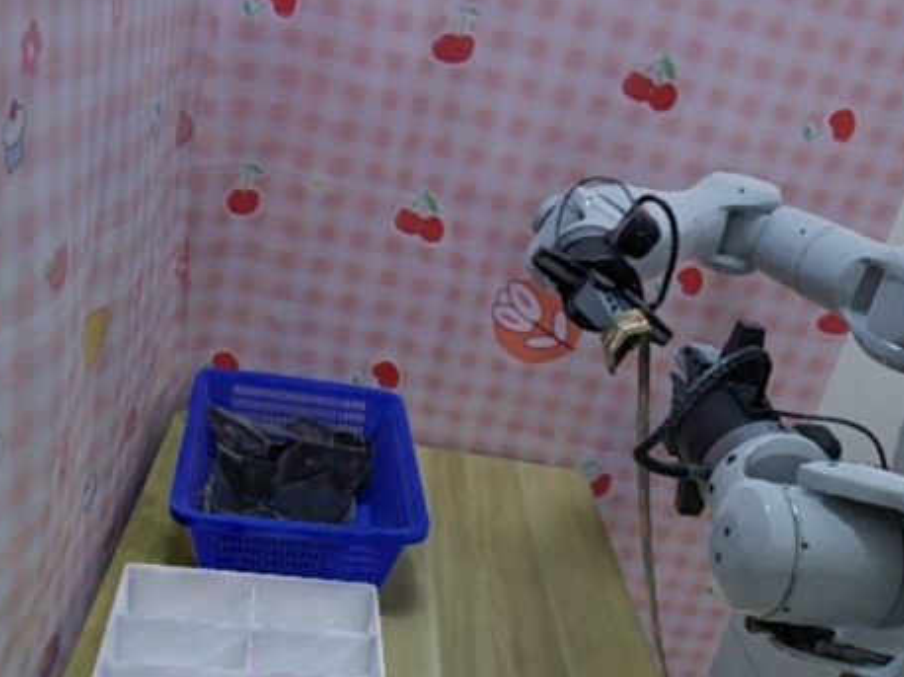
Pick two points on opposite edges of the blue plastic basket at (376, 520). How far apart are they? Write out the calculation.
Physical span ≈ 27.1 cm
Edges: (175, 464), (424, 492)
Span in pixels = √((424 - 175)² + (492 - 464)²) = 251 px
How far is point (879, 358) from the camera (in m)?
1.03
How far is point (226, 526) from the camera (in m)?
0.97
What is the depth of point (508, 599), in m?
1.14
